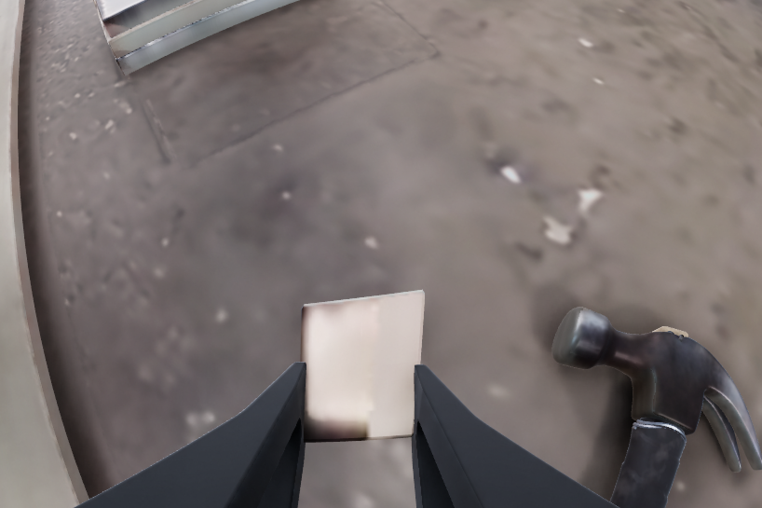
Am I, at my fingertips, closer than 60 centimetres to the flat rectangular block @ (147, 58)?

yes

